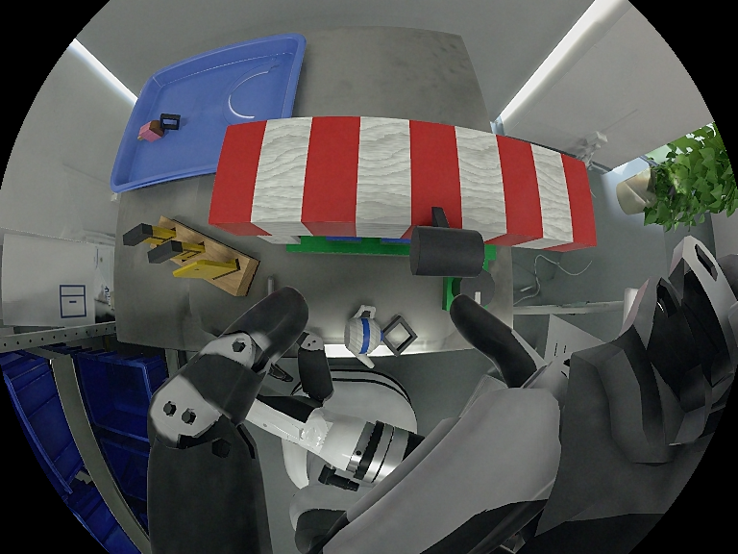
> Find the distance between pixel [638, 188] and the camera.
The camera sees pixel [638, 188] at a depth of 91.8 cm.
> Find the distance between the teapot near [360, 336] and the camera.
The camera sees the teapot near [360, 336] at a depth of 25.2 cm.
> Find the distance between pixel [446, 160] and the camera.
The camera sees pixel [446, 160] at a depth of 13.1 cm.
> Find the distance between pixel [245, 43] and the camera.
The camera sees pixel [245, 43] at a depth of 26.8 cm.
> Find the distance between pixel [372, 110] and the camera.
The camera sees pixel [372, 110] at a depth of 30.3 cm.
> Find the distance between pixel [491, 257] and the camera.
The camera sees pixel [491, 257] at a depth of 28.5 cm.
